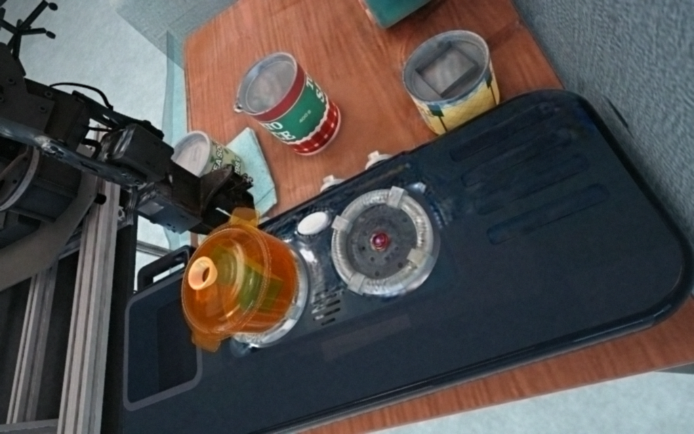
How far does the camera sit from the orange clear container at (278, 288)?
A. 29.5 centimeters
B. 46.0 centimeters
A
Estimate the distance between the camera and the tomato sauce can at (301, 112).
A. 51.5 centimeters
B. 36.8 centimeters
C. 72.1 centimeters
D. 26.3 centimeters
B
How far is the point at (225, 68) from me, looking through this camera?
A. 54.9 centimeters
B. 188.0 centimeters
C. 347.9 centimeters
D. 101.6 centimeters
A
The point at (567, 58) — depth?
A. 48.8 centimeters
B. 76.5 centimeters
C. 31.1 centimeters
C
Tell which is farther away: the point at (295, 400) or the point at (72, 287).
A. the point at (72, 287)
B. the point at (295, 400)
A
